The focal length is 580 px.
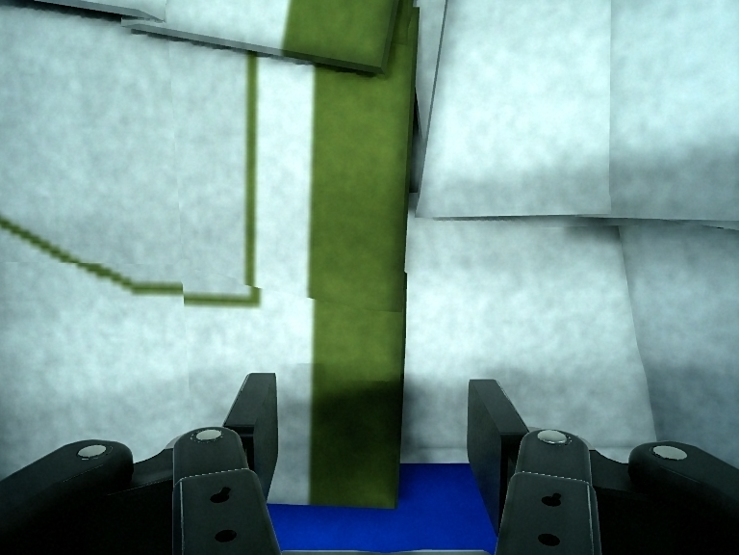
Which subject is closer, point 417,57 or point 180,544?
point 180,544

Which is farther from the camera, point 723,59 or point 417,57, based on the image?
point 417,57

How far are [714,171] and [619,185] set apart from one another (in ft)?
0.07

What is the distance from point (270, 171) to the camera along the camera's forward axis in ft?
0.53

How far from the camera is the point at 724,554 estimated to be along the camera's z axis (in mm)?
94

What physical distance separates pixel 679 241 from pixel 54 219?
170 mm

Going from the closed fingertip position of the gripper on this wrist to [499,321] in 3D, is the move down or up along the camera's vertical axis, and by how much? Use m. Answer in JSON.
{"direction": "up", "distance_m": 0.024}

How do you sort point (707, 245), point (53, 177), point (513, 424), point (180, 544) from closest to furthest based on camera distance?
point (180, 544), point (513, 424), point (707, 245), point (53, 177)

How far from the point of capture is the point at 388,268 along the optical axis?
0.17m

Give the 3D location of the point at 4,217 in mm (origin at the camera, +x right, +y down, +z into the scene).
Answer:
(-104, -17, 166)

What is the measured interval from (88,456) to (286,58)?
0.11 metres

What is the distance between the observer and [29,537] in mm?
82

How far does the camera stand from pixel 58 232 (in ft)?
0.55

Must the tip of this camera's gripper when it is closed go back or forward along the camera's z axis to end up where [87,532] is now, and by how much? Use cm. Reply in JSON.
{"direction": "back", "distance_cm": 5.9}

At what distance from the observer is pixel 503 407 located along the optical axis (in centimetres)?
12.8

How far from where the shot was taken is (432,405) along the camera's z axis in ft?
0.57

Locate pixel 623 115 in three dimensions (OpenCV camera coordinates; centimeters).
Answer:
(6.0, -3.9, 13.9)

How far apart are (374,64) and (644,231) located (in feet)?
0.27

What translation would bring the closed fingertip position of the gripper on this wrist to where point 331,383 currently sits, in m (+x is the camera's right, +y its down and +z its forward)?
(-0.013, -0.005, 0.019)

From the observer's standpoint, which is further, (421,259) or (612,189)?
(421,259)

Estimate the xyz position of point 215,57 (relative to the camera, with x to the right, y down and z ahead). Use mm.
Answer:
(-42, -60, 158)

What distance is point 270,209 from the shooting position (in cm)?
16.4

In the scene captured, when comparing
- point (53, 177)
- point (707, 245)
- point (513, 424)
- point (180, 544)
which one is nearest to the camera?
point (180, 544)

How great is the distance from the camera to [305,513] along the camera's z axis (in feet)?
0.62

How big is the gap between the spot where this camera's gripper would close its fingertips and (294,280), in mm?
45
